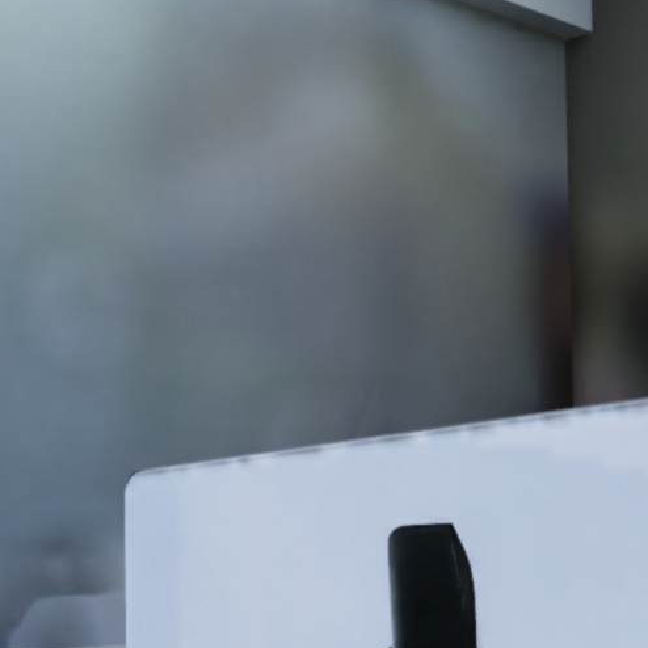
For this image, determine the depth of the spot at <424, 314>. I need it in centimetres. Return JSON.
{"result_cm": 126.3}

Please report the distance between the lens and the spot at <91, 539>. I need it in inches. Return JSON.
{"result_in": 40.4}

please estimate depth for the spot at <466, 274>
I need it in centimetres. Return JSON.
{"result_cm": 130.3}

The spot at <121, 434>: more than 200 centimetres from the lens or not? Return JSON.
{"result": false}

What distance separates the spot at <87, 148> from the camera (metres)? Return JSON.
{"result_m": 1.062}

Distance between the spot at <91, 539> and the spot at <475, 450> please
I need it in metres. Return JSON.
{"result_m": 0.821}

